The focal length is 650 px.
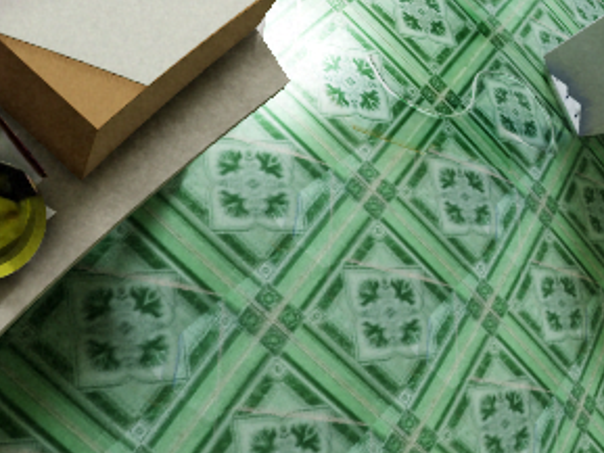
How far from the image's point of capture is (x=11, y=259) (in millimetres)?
515

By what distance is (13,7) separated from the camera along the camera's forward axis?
497 millimetres

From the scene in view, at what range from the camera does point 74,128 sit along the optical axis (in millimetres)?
518

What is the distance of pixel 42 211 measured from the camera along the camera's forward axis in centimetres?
54.1

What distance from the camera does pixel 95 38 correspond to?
52.2 centimetres

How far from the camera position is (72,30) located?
51.5 cm

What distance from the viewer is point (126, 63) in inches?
20.75

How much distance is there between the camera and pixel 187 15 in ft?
1.880

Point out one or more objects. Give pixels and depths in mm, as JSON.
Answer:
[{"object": "cardboard box", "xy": [28, 84], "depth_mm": 510}]
